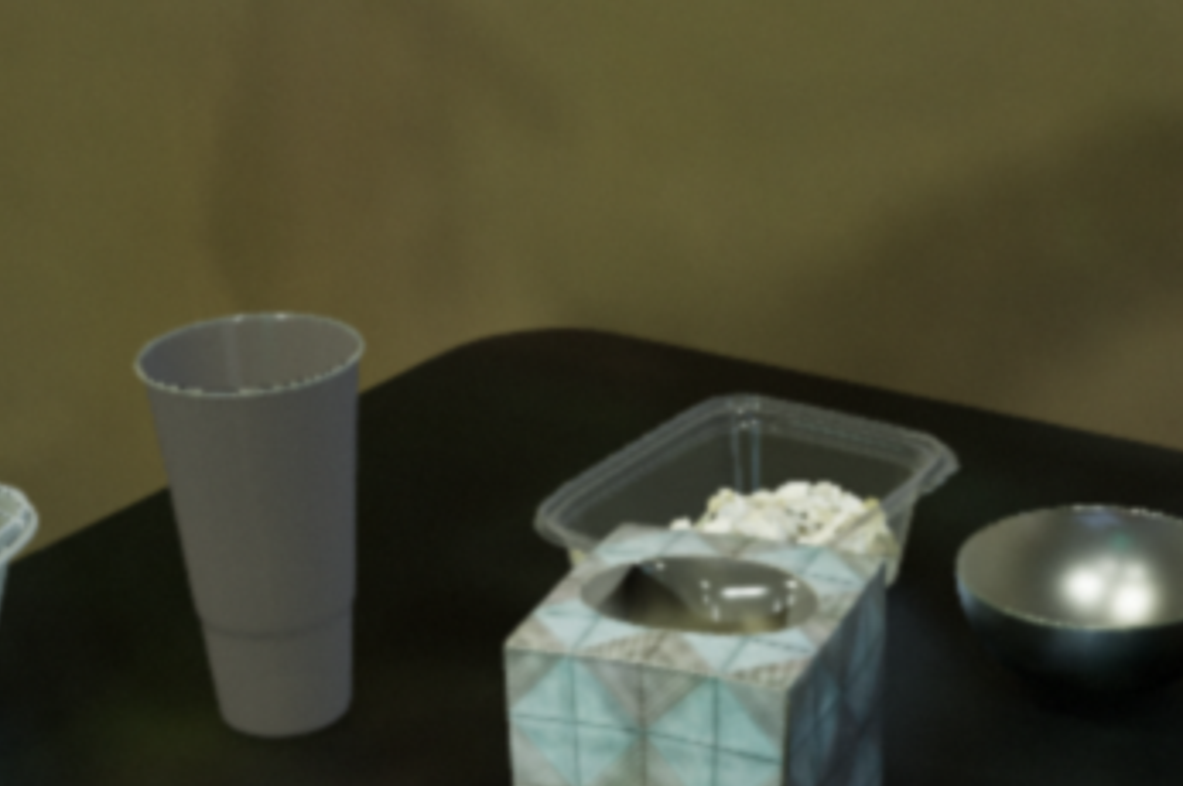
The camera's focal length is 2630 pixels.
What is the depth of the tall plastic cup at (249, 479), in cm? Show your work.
Physical size ≈ 18.7 cm
Opposite edges: (249, 310), (249, 733)
Apparent size = 733 − 310 = 423 px
Depth = focal length × physical size / apparent size = 2630 × 18.7 / 423 = 116.3 cm
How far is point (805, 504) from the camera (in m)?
1.282
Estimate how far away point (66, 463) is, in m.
2.021
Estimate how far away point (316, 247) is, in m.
1.782
